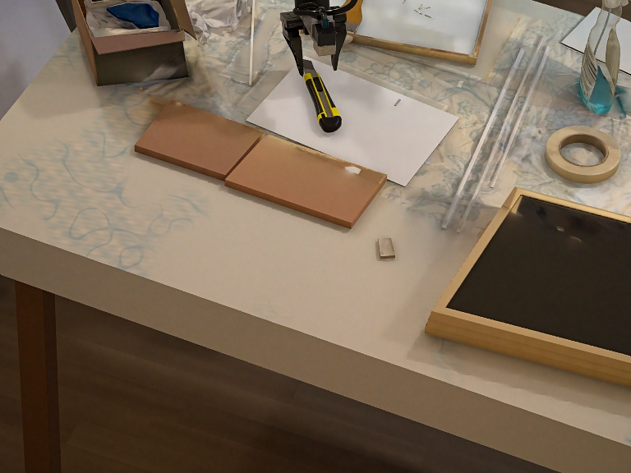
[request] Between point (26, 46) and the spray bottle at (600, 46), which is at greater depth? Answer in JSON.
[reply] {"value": "point (26, 46)"}
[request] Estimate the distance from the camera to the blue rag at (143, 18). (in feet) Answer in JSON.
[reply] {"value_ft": 11.9}
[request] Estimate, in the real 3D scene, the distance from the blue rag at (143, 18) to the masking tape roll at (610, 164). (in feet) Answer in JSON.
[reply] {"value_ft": 2.6}
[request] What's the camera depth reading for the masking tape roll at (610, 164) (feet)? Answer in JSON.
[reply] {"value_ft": 11.5}
